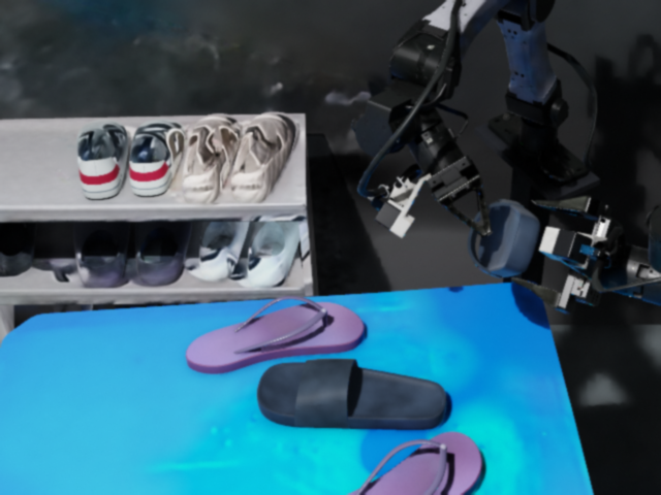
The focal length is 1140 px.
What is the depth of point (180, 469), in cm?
150.0
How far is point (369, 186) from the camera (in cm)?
242.0
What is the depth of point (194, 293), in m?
2.071
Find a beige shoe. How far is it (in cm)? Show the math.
Position in the image: (209, 179)
Endpoints: (185, 154), (232, 163)
Size in the image = √((232 − 185)² + (163 − 154)²) = 48 px
Actual size ≈ 8.4 cm
Depth = focal length × actual size / size in the image = 1140 × 8.4 / 48 = 199.5 cm
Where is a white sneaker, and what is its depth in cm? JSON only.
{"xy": [216, 252], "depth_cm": 207.6}
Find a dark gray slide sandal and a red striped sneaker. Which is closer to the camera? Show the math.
Dark gray slide sandal: at (284, 404), depth ≈ 154.6 cm
Red striped sneaker: at (152, 176), depth ≈ 193.7 cm
Depths: 154.6 < 193.7
Closer to the camera: dark gray slide sandal
